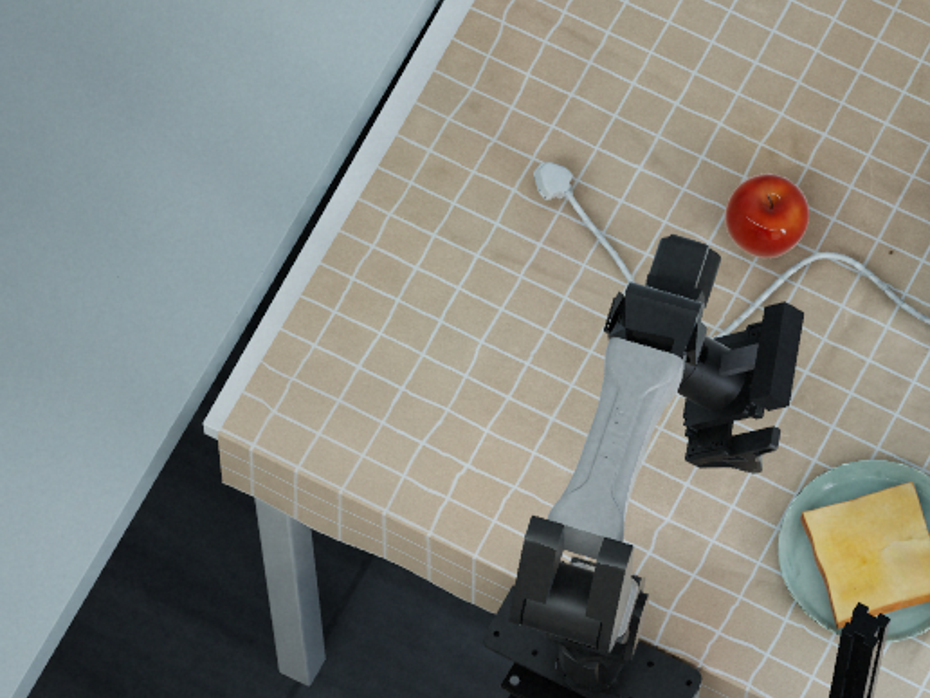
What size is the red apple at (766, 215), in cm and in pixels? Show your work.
Actual span: about 8.0 cm
Edge pixels: (737, 245), (796, 185)
Span in the image = sqrt((796 - 737)^2 + (245 - 185)^2) = 84 px
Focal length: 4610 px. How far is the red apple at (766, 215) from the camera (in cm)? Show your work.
Distance from the camera = focal length * actual span / span in the image = 4610 * 8.0 / 84 = 439.0 cm
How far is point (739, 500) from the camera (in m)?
4.356
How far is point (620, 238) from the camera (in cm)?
446.2
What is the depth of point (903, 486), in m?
4.340
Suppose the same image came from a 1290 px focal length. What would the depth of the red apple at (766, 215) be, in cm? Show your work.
Distance from the camera = focal length * actual span / span in the image = 1290 * 8.0 / 84 = 122.9 cm
